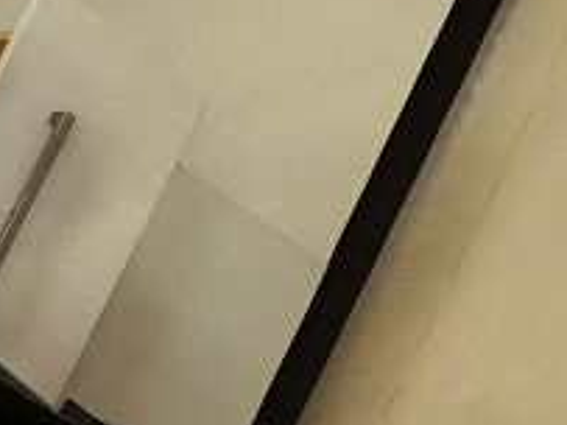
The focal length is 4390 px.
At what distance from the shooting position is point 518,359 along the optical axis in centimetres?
458.9

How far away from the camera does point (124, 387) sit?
4687mm

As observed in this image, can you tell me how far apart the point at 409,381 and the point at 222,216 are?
27.0 centimetres

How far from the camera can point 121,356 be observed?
15.374ft

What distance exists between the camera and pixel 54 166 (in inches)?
170.81

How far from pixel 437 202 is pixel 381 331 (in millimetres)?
166

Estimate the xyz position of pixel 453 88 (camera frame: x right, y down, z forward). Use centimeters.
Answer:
(19.4, -14.2, 500.4)

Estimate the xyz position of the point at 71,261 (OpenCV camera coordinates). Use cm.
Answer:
(-21.0, 4.8, 434.6)

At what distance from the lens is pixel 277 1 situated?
479.7cm

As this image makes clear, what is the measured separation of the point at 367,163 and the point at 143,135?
51.5cm

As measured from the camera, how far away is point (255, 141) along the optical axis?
4.78 metres

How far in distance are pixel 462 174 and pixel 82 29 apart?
68.4 cm

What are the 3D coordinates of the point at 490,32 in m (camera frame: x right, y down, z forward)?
(0.236, -0.206, 5.023)

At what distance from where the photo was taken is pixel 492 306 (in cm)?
468.8

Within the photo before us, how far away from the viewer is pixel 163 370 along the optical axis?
185.49 inches

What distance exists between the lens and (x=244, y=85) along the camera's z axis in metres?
4.77
